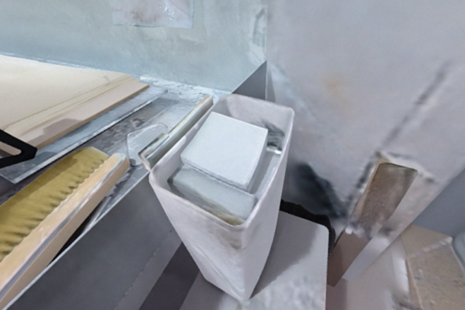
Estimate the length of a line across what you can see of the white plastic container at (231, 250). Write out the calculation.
True size ~ 22.6 cm
Edge pixels: (198, 268), (233, 93)
Size in the image = sqrt((233 - 198)**2 + (268 - 93)**2) = 178 px
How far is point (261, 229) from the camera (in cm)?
19.0
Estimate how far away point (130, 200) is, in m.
0.16
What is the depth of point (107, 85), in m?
0.41
